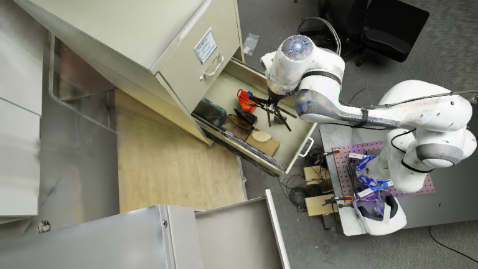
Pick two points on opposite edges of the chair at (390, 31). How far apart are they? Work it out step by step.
Physical size ≈ 53.0 cm
Edges: (348, 31), (421, 31)
Size in pixels = 421 - 348 = 73 px
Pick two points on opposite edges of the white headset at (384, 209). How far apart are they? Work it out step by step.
Physical size ≈ 20.5 cm
Edges: (361, 222), (398, 203)
Size in pixels = √((398 - 361)² + (222 - 203)²) = 42 px
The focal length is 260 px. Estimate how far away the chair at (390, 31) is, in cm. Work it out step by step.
Depth = focal length × physical size / size in pixels = 260 × 53.0 / 73 = 188.8 cm
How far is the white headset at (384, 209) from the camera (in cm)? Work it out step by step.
Depth = focal length × physical size / size in pixels = 260 × 20.5 / 42 = 126.9 cm
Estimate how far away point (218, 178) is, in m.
1.330
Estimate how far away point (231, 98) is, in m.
1.291
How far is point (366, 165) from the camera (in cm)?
125.8
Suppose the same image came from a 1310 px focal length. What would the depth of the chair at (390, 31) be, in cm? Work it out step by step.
Depth = focal length × physical size / size in pixels = 1310 × 53.0 / 73 = 951.1 cm
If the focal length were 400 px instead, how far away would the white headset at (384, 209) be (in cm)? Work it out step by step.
Depth = focal length × physical size / size in pixels = 400 × 20.5 / 42 = 195.2 cm
